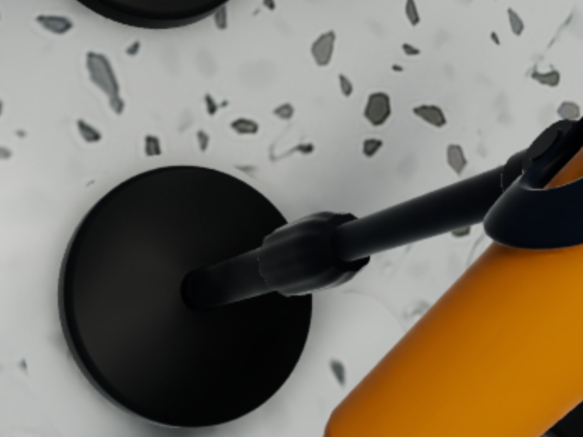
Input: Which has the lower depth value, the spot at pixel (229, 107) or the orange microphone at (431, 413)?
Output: Should be the orange microphone at (431, 413).
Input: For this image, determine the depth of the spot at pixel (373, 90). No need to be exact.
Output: About 50cm.
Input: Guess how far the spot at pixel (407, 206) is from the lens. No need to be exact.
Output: Estimated at 26cm.
